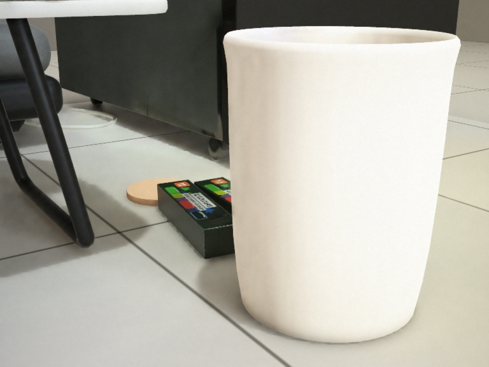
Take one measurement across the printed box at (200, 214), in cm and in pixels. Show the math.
Actual size ~ 5.2 cm
Opposite edges: (180, 233), (215, 201)
Apparent size = sqrt((215 - 180)**2 + (233 - 201)**2) = 47 px
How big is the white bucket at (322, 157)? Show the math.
Actual size ~ 27.9 cm
Opposite edges: (341, 26), (341, 342)
Apparent size = 342 - 26 = 316 px
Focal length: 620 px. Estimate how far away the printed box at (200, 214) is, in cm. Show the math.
Distance = focal length * actual size / apparent size = 620 * 5.2 / 47 = 68.6 cm
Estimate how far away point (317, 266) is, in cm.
45.6
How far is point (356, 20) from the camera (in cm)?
96.6
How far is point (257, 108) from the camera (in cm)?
44.3
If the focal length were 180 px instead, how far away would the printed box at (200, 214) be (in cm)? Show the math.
Distance = focal length * actual size / apparent size = 180 * 5.2 / 47 = 19.9 cm
